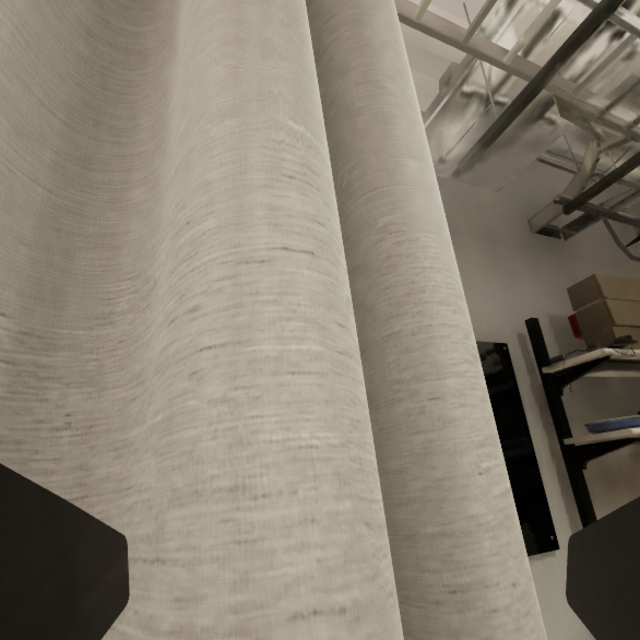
Tell me how far into the scene pixel (406,424) sits, measured from the camera.
Answer:
Looks like 217 millimetres.
Which one is less deep in the scene, pixel (484,439) or pixel (375,509)?
Answer:
The nearer one is pixel (375,509).
Is pixel (585,597) nearer the camera than pixel (256,292), or is it the reverse?
Answer:
Pixel (585,597) is closer to the camera.
